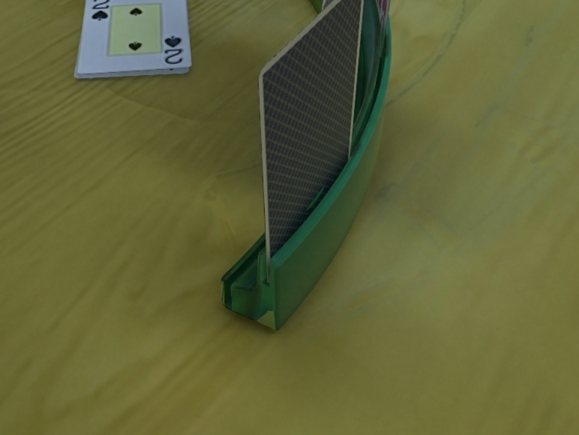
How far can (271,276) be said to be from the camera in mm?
211

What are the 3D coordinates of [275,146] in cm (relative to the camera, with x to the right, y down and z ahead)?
(-0.4, -2.0, 17.7)

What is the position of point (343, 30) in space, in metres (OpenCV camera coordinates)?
(0.017, -0.058, 0.190)

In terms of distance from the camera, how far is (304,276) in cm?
23.1

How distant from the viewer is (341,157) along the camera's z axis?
23.5 cm

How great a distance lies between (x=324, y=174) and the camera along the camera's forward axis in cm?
22.4

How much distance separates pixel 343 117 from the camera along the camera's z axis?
0.220 meters

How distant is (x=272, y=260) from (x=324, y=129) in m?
0.047

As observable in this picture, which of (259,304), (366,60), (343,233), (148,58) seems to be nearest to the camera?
(259,304)

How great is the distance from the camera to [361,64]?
32.1cm

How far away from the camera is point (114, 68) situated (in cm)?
33.6

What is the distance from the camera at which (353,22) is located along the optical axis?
0.196 m

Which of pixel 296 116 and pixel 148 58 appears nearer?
pixel 296 116

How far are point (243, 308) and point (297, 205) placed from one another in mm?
48

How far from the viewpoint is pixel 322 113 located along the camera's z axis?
20.1cm

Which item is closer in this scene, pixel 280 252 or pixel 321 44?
pixel 321 44

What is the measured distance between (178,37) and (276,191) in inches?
8.05

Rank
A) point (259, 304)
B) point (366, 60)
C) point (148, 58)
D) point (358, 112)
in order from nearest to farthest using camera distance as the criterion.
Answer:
point (259, 304), point (358, 112), point (366, 60), point (148, 58)

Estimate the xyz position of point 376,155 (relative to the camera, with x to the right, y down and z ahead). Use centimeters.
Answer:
(4.1, -2.9, 29.1)

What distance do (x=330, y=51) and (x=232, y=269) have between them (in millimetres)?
88

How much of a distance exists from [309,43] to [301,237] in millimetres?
69

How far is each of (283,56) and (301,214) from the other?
2.80 inches
